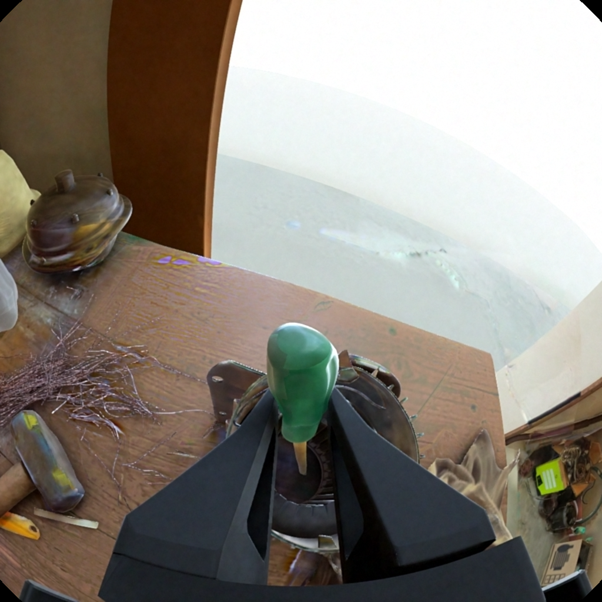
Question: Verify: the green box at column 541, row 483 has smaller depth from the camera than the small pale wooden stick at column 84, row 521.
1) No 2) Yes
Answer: 1

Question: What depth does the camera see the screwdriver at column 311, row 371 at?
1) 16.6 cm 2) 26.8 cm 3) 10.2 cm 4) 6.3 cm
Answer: 4

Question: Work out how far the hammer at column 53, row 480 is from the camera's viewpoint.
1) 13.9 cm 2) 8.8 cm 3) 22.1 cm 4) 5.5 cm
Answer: 1

